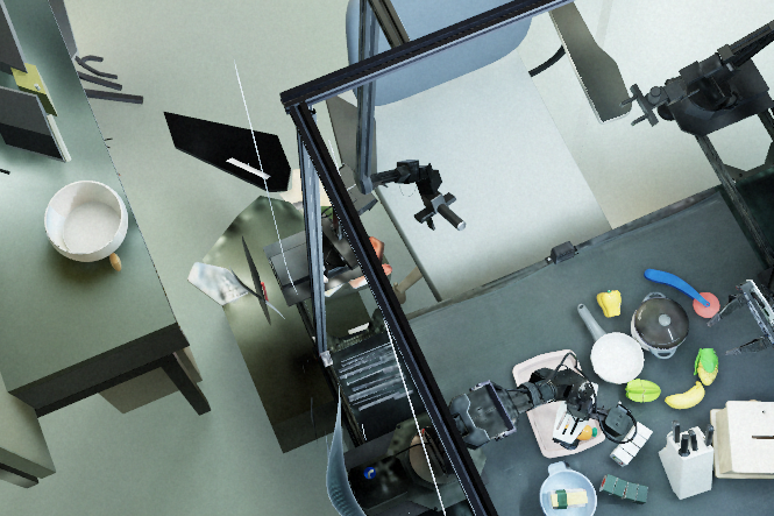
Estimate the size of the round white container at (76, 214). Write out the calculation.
Physical size ≈ 17.8 cm
Opposite edges: (44, 221), (128, 221)
Apparent size = 128 - 44 = 84 px
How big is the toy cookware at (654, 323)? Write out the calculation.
Physical size ≈ 11.9 cm
Opposite edges: (634, 323), (689, 323)
Apparent size = 689 - 634 = 55 px
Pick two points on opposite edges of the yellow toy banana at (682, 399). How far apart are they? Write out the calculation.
Physical size ≈ 8.3 cm
Opposite edges: (670, 406), (704, 389)
Apparent size = √((704 - 670)² + (406 - 389)²) = 38 px
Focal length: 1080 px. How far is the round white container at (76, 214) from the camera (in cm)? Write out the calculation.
Depth = focal length · physical size / apparent size = 1080 · 17.8 / 84 = 228.9 cm
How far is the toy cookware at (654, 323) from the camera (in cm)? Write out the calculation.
Depth = focal length · physical size / apparent size = 1080 · 11.9 / 55 = 233.7 cm
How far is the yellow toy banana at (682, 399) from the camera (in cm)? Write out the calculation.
Depth = focal length · physical size / apparent size = 1080 · 8.3 / 38 = 235.9 cm
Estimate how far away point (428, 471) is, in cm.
223.5
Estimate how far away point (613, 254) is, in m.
2.487
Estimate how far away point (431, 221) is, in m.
2.403
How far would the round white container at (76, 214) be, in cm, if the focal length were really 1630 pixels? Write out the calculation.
Depth = focal length · physical size / apparent size = 1630 · 17.8 / 84 = 345.4 cm
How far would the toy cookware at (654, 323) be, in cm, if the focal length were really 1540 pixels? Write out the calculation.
Depth = focal length · physical size / apparent size = 1540 · 11.9 / 55 = 333.2 cm
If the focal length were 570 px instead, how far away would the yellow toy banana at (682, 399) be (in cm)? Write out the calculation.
Depth = focal length · physical size / apparent size = 570 · 8.3 / 38 = 124.5 cm
